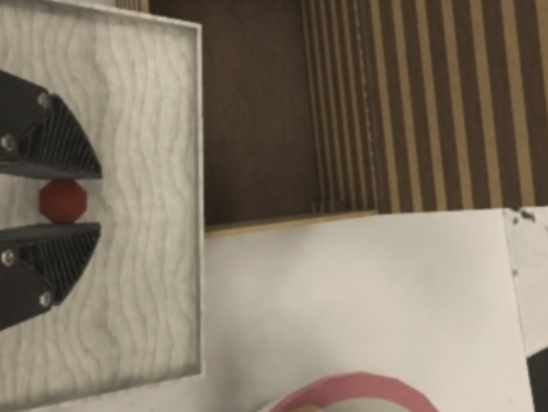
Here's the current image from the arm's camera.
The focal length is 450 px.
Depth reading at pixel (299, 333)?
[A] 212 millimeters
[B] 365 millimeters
B
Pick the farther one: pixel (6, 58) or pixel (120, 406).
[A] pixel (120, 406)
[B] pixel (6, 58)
A
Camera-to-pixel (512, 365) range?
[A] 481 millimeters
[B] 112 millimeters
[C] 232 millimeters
A
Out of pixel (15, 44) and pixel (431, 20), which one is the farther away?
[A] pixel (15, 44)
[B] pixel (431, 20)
B
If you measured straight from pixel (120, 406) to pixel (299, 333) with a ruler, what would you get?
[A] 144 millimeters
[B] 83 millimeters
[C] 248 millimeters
A
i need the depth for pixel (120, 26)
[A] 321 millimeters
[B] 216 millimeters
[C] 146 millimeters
B
